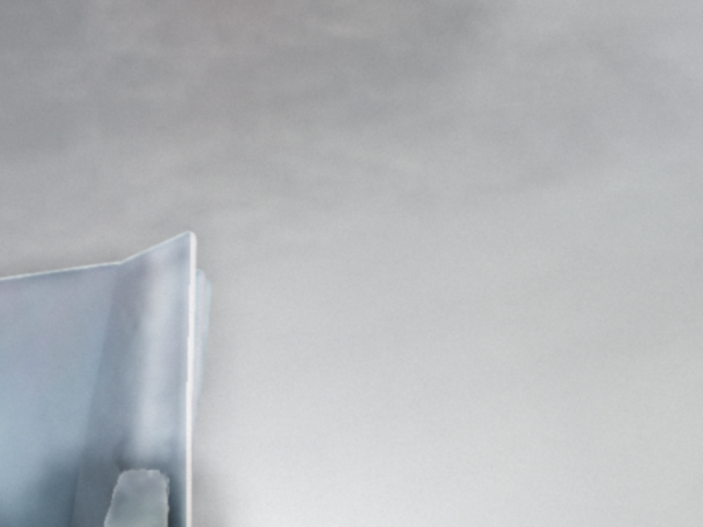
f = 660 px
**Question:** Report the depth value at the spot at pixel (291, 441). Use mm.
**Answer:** approximately 154 millimeters

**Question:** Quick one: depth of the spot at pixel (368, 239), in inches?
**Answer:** approximately 7.5 inches

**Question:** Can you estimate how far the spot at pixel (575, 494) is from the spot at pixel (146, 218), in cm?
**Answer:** approximately 12.3 centimeters

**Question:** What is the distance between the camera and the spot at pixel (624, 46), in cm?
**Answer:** approximately 25.8 centimeters

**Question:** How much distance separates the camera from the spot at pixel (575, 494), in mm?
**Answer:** approximately 165 millimeters

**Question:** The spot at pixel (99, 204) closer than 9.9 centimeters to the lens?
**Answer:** no

